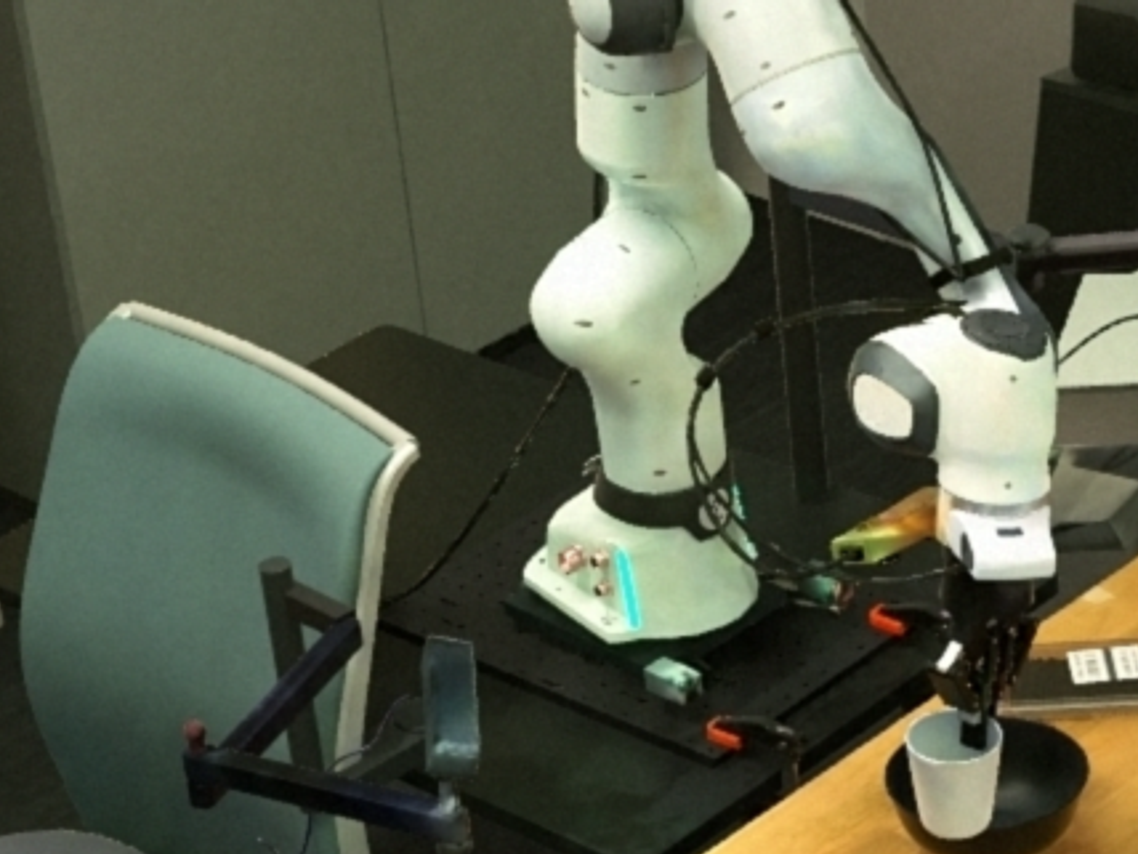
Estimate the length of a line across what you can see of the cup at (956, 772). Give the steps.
Real size ~ 6.7 cm
Edges: (912, 772), (997, 772)
Size in the image = 997 - 912 = 85 px
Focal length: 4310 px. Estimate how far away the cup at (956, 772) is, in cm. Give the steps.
Depth = focal length * real size / size in the image = 4310 * 6.7 / 85 = 339.7 cm
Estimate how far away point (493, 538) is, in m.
4.104
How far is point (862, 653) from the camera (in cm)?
387.3
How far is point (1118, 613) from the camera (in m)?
3.909
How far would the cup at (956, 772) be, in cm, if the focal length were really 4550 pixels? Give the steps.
Depth = focal length * real size / size in the image = 4550 * 6.7 / 85 = 358.6 cm
